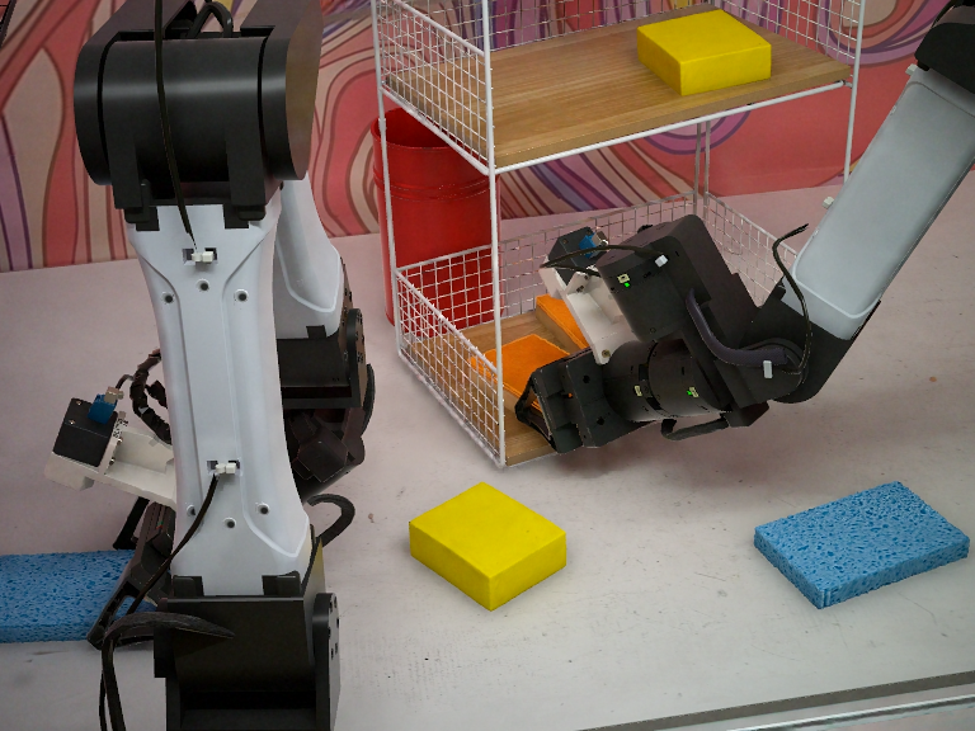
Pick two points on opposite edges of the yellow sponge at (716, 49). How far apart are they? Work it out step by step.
Real size ≈ 9.2 cm
Opposite edges: (643, 64), (764, 40)
Size in pixels = √((764 - 643)² + (64 - 40)²) = 123 px
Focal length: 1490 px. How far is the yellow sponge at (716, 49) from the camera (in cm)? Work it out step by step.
Distance = focal length × real size / size in pixels = 1490 × 9.2 / 123 = 111.4 cm
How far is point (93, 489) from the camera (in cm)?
109.5
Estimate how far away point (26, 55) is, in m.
1.357
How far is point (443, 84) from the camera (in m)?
1.099
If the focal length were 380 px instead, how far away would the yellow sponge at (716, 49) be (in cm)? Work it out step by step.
Distance = focal length × real size / size in pixels = 380 × 9.2 / 123 = 28.4 cm
